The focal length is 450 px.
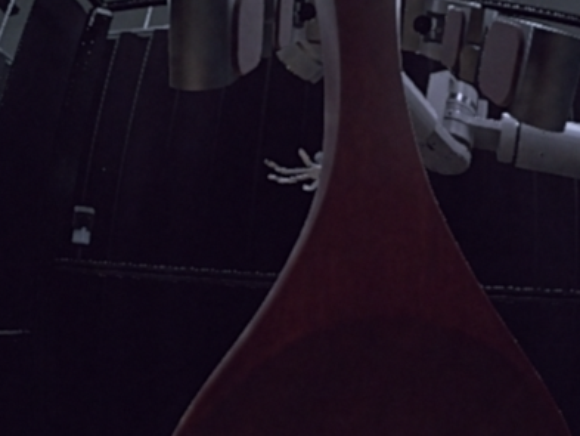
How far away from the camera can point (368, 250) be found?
6.0cm

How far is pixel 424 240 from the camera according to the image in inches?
2.34

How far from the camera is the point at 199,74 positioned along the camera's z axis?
0.447ft

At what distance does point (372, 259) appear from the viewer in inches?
2.34

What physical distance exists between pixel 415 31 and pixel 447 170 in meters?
0.530

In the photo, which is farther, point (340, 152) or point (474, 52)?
point (474, 52)

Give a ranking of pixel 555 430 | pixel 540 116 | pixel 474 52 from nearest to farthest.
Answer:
pixel 555 430
pixel 540 116
pixel 474 52

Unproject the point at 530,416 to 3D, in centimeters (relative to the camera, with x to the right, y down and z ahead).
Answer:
(3.6, 2.9, 5.6)

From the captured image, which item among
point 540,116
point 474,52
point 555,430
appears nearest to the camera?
point 555,430

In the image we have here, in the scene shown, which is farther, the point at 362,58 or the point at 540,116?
the point at 540,116

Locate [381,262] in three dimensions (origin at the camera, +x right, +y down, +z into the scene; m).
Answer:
(0.012, 0.006, 0.059)

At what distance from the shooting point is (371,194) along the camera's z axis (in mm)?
61

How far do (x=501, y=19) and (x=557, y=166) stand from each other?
626 millimetres

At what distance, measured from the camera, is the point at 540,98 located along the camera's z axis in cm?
12.5

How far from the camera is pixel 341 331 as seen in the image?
58 millimetres

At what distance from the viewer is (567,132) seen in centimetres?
63.6

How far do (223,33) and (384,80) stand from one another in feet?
0.278

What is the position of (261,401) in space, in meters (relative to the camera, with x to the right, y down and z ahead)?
(-0.004, 0.025, 0.059)

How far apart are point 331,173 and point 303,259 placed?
0.013 m

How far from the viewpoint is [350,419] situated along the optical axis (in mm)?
60

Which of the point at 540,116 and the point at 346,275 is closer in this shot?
the point at 346,275

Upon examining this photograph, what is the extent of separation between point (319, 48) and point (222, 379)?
0.526 metres

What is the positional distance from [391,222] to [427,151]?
27.47 inches
